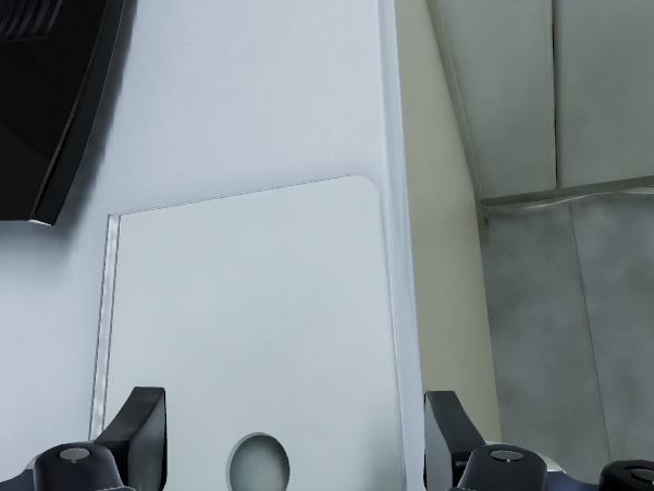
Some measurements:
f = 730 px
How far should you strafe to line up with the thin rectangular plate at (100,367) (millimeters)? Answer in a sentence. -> The arm's lateral step to align the jaws with the thin rectangular plate at (100,367) is 63 mm to the left.
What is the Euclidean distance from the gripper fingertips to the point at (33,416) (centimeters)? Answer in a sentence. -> The gap between the jaw tips and the point at (33,416) is about 13.8 cm.
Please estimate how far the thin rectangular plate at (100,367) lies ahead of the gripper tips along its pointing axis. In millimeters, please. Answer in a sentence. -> Projected onto the approach axis, the distance from the fingertips to the thin rectangular plate at (100,367) comes to 67 mm.
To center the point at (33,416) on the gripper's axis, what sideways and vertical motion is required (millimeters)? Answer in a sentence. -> Move the gripper 95 mm to the left and 34 mm down.
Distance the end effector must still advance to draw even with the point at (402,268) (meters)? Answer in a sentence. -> In the gripper's forward direction, the gap from the tips to the point at (402,268) measures 0.098 m.
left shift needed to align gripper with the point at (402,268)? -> No.
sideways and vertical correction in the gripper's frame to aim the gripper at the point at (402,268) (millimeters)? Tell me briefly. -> It's 36 mm to the right and 18 mm up.
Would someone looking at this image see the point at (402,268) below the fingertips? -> No.
